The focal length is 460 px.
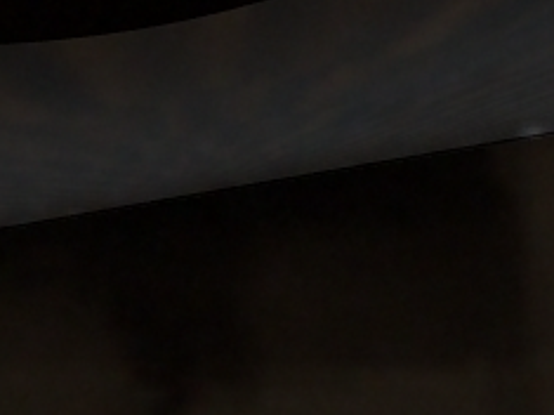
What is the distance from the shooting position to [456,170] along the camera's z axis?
0.492 feet

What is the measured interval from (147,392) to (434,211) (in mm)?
101

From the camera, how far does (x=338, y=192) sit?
143 millimetres

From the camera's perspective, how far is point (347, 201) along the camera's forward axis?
5.65 inches

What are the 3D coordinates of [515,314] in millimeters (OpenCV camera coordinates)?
(68, 33, 150)

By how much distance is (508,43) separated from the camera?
0.03 m

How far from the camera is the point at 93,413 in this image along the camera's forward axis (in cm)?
12.5

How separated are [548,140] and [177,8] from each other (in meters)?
0.16

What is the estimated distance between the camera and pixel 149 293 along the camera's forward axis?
0.429ft

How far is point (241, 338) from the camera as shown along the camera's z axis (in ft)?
0.44

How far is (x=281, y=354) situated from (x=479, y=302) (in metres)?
0.06

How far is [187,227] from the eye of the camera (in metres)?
0.13

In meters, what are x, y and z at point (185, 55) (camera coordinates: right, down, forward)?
(-0.004, -0.006, 0.020)

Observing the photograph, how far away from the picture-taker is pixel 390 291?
0.472 feet

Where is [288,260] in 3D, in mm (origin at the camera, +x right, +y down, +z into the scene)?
(2, 16, 139)
